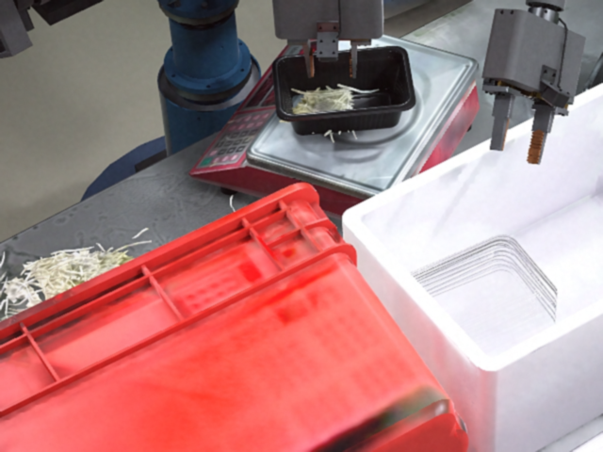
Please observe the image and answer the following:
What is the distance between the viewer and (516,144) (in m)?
2.34

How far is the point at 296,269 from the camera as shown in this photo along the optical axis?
1947 mm

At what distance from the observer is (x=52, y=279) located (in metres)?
2.47

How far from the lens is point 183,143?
2933mm

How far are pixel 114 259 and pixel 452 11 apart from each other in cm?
67.8

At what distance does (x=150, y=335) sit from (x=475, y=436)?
1.554 feet

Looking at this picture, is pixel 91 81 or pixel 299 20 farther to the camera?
pixel 91 81

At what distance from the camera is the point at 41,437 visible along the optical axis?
71.82 inches

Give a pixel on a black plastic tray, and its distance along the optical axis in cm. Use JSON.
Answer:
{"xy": [370, 70], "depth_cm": 253.6}

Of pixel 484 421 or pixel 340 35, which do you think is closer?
pixel 484 421

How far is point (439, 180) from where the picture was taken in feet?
7.55

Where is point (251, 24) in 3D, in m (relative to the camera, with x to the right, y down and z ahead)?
(-0.107, -0.428, 3.997)

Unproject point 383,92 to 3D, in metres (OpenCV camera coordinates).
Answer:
(0.112, -0.181, 2.548)

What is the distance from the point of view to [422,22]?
397.2 centimetres

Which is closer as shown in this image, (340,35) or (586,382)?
(586,382)

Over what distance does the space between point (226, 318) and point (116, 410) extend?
153 mm

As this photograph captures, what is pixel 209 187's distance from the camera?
2586 millimetres

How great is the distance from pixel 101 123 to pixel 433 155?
143.3cm
